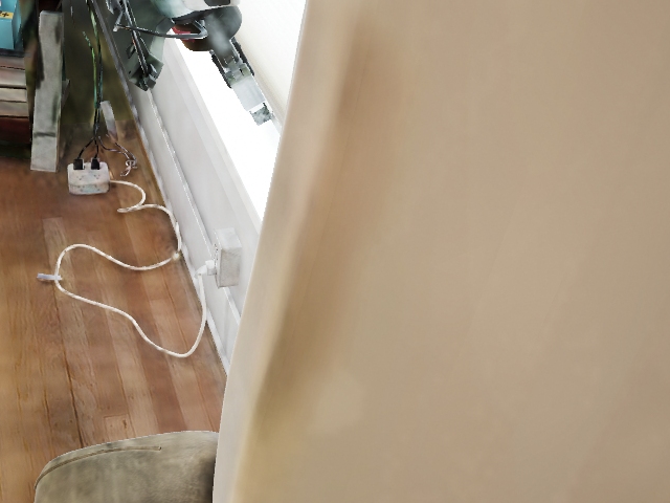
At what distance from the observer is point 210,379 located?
193.1cm

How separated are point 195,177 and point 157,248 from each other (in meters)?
0.250

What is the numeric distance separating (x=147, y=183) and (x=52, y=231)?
318 mm

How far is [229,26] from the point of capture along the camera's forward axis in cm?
97.1

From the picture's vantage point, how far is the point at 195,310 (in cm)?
209.0

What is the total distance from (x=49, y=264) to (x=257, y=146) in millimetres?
1094

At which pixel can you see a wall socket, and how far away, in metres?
(229, 272), 1.803 metres

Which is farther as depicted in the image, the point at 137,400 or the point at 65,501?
the point at 137,400

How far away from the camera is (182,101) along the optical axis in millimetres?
2132

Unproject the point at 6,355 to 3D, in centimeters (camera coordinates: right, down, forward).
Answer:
(-70.8, 22.5, 189.9)

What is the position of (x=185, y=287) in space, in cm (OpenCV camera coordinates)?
(-36.3, 8.8, 214.7)

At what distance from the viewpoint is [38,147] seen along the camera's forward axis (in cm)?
237.9

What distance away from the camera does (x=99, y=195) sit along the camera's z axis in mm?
2378

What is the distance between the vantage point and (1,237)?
2.191m

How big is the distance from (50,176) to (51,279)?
0.440 metres

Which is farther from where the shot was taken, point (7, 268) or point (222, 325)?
point (7, 268)

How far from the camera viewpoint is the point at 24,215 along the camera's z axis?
226.9 centimetres
